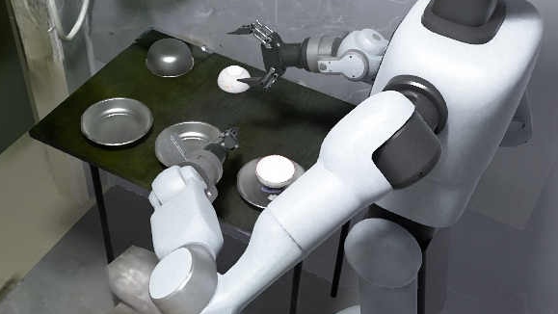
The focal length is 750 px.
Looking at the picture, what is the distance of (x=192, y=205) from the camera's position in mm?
1200

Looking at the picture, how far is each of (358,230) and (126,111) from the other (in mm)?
742

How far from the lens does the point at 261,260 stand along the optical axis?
1000 millimetres

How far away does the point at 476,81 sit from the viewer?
1.030 m

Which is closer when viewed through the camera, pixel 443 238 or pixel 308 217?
pixel 308 217

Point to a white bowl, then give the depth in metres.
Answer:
(271, 170), 1.692 metres

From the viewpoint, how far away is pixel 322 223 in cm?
99.5

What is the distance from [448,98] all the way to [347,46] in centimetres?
41.1

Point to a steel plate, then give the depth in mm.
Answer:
(111, 123), 1791 mm

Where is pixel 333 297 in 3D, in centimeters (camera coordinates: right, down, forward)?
(17.4, 44.5, 237.4)

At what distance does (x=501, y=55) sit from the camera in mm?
1046

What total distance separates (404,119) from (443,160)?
0.191m

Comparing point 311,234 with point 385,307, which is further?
point 385,307

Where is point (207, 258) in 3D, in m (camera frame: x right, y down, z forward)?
(-0.101, 0.143, 1.057)

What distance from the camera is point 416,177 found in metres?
0.998

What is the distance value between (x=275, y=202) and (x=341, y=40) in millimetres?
575

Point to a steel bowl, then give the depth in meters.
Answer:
[163,50], 1.921 meters

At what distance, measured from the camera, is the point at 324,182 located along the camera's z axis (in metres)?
0.993

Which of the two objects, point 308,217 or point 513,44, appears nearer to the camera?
point 308,217

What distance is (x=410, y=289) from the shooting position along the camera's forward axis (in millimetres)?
1404
